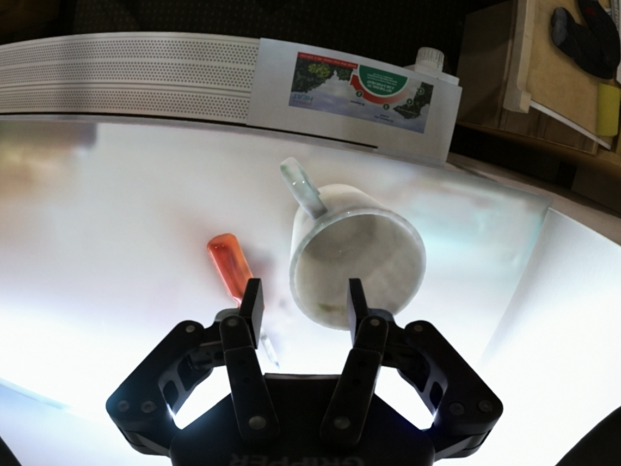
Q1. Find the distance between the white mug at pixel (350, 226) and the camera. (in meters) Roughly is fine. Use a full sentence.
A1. The white mug at pixel (350, 226) is at a depth of 0.30 m.

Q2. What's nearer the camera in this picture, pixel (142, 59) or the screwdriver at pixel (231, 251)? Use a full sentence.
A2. Checking pixel (142, 59) against the screwdriver at pixel (231, 251), the one with less depth is the screwdriver at pixel (231, 251).

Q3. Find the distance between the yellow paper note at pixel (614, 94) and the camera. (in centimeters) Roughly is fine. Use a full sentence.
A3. Measured from the camera, the yellow paper note at pixel (614, 94) is 31 cm away.

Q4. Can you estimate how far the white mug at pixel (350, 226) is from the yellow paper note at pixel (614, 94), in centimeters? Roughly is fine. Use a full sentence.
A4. The yellow paper note at pixel (614, 94) and the white mug at pixel (350, 226) sit about 50 cm from each other.

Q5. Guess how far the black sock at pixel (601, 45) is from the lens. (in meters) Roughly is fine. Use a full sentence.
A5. The black sock at pixel (601, 45) has a depth from the camera of 0.28 m.

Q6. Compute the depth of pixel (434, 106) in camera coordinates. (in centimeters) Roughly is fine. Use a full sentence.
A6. Seen from the camera, pixel (434, 106) lies at a depth of 42 cm.

